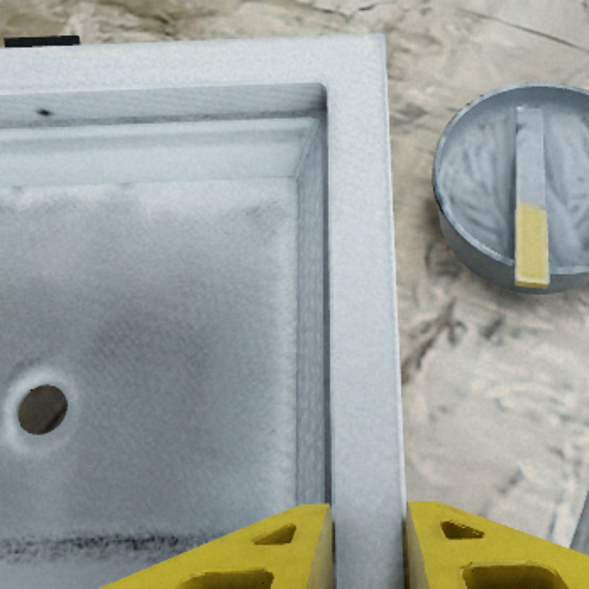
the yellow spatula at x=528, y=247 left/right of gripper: Right.
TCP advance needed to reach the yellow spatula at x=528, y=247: 0.072 meters.
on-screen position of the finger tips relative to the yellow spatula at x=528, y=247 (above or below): Below.
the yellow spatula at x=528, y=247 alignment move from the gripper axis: Right 0.040 meters, up 0.021 meters.
